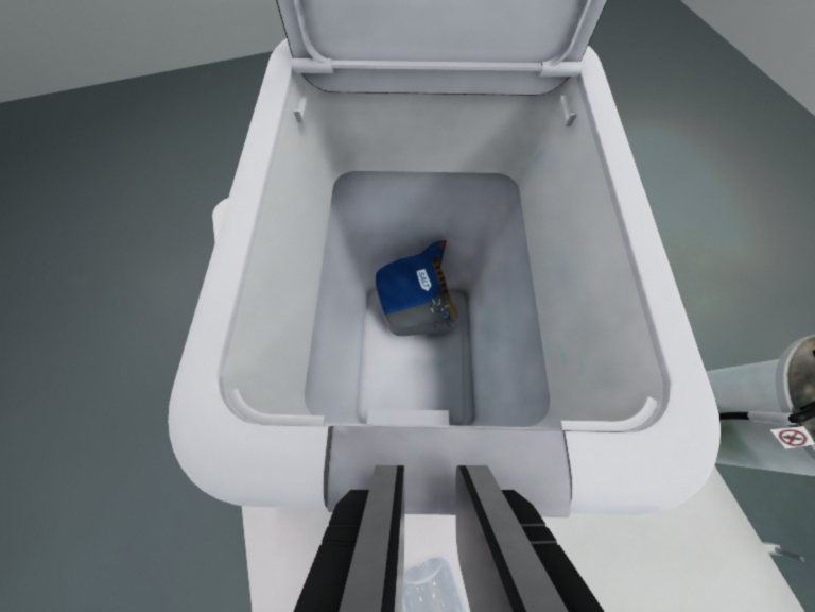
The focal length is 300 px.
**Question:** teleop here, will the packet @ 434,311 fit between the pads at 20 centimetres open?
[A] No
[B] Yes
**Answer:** B

